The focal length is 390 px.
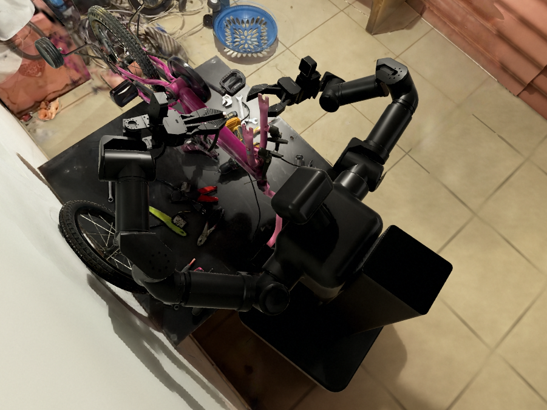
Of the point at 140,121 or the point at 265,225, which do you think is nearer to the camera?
the point at 140,121

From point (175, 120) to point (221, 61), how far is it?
0.894m

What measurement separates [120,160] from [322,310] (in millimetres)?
998

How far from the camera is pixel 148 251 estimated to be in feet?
2.803

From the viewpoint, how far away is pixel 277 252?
41.10 inches

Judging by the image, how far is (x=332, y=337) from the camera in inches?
71.67

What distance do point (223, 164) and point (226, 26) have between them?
1658 millimetres

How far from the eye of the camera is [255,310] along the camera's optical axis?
6.092 ft

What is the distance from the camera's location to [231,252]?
147.4 cm

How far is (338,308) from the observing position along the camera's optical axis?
4.449 ft

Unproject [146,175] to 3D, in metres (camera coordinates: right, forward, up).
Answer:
(-0.307, 0.957, 0.071)

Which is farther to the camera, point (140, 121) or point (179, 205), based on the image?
point (179, 205)

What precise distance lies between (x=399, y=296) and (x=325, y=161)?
33.09 inches

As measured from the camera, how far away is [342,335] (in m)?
1.708

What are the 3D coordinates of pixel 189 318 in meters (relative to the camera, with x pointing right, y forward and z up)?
(-0.296, 1.381, -0.400)

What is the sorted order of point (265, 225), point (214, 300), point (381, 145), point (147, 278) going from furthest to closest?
point (265, 225)
point (381, 145)
point (214, 300)
point (147, 278)

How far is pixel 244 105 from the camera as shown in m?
1.720
